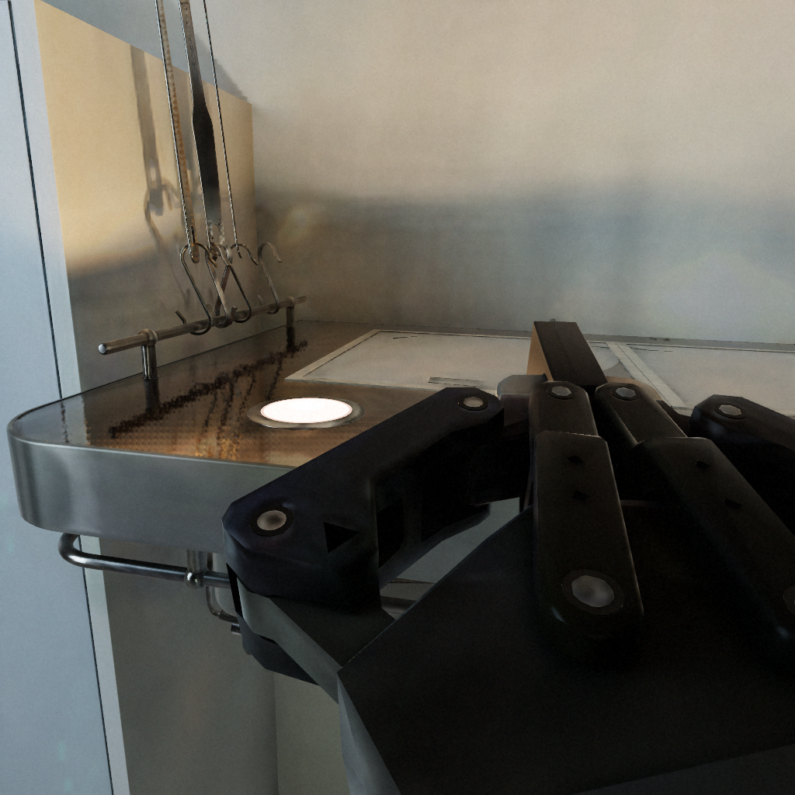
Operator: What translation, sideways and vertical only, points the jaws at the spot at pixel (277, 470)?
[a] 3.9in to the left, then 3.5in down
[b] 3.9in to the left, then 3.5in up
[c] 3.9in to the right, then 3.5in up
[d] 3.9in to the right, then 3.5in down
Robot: a
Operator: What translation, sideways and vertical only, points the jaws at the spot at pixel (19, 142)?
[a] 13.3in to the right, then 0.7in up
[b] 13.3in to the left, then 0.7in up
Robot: b
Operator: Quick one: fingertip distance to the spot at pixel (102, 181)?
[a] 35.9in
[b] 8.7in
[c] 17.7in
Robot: c
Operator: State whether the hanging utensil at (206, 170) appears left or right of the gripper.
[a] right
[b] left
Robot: b
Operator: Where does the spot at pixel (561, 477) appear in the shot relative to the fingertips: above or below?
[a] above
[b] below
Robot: b
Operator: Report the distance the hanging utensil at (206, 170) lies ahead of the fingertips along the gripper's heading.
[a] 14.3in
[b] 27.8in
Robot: a
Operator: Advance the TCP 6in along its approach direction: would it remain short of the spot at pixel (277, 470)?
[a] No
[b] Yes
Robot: a
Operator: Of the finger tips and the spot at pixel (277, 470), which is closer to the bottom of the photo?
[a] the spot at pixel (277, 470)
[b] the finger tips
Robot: a
